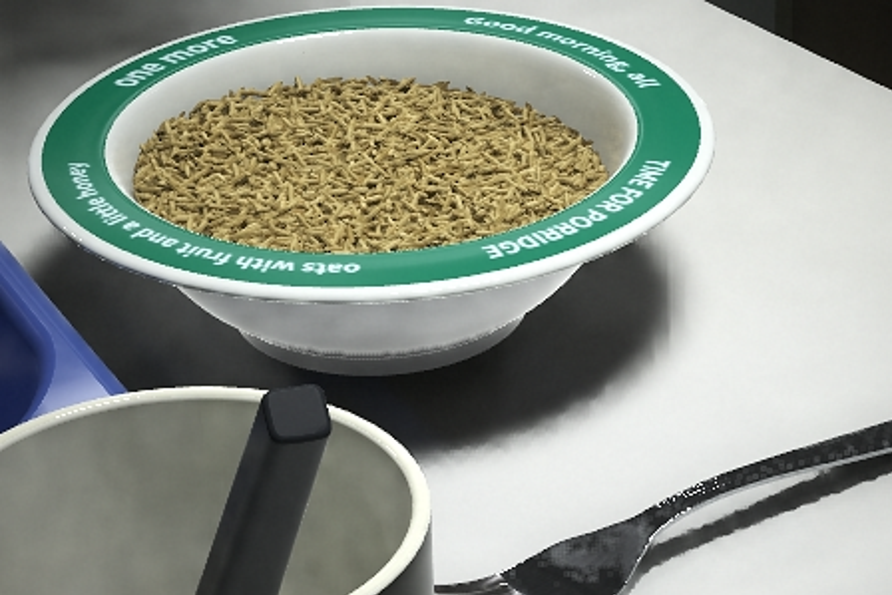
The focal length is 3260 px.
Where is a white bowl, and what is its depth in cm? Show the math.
Pixel: (620, 110)
Opposite edges: (31, 191), (694, 191)
Size in pixels = 694 − 31 = 663 px
Real size ≈ 15.7 cm
Distance from the camera = focal length × real size / size in pixels = 3260 × 15.7 / 663 = 77.2 cm
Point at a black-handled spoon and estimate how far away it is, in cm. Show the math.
Pixel: (223, 592)
Opposite edges: (227, 503), (300, 528)
Size in pixels = √((300 − 227)² + (528 − 503)²) = 77 px
Real size ≈ 1.2 cm
Distance from the camera = focal length × real size / size in pixels = 3260 × 1.2 / 77 = 50.8 cm
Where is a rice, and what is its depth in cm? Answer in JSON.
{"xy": [490, 124], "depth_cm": 83.2}
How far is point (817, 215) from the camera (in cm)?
85.5
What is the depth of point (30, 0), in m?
1.00
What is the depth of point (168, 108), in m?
0.82
